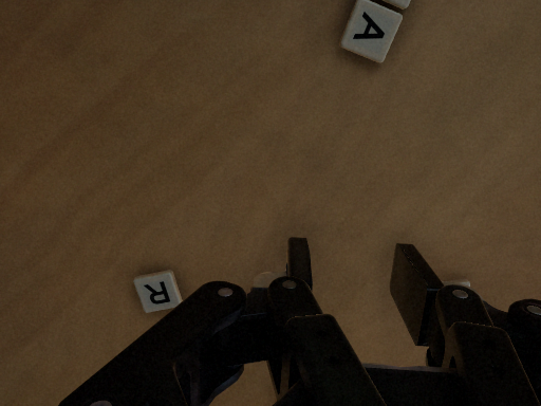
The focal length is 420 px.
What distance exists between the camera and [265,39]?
167mm

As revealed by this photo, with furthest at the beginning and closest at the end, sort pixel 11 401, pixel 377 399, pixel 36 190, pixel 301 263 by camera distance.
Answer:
1. pixel 11 401
2. pixel 36 190
3. pixel 301 263
4. pixel 377 399

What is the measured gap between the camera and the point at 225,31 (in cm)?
16.6

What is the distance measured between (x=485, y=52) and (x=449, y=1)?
0.97 inches

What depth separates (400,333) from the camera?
21.1cm

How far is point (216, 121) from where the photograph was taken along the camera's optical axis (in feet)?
0.58

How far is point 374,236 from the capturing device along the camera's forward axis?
194mm

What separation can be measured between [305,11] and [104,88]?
0.09 meters

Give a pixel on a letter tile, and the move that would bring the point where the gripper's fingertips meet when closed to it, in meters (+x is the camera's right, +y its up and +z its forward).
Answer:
(370, 23), offset (0.007, 0.091, -0.009)

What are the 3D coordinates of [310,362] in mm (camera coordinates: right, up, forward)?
(8, -32, 85)

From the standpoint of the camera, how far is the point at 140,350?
92 millimetres

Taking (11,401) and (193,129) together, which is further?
(11,401)

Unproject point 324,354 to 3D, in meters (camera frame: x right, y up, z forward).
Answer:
(0.011, -0.031, 0.087)

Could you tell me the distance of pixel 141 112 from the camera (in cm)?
17.6

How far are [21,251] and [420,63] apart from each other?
0.637ft

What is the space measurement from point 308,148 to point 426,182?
5.4cm

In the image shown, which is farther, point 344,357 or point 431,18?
point 431,18

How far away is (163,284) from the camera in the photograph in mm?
198
